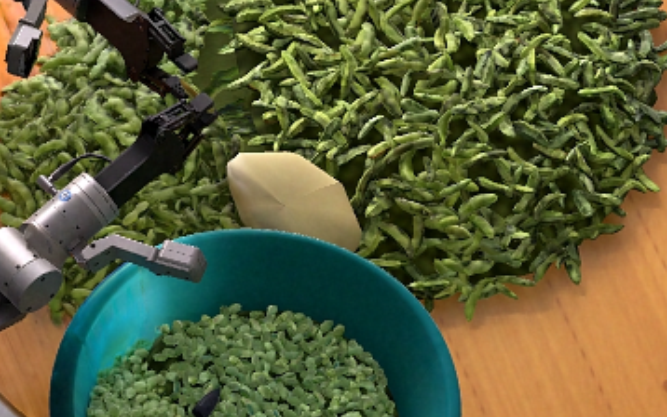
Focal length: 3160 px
Quick one: depth of the teal basin located at column 330, row 350?
(A) 19.49 m
(B) 3.32 m
(C) 10.80 m
(D) 5.99 m

(B)

depth from camera for pixel column 366, row 360
(A) 1.29 m
(B) 2.07 m
(C) 3.32 m
(D) 0.80 m

(C)

For this image, determine the depth of pixel column 394, row 147.
(A) 7.34 m
(B) 1.60 m
(C) 3.43 m
(D) 0.75 m

(C)

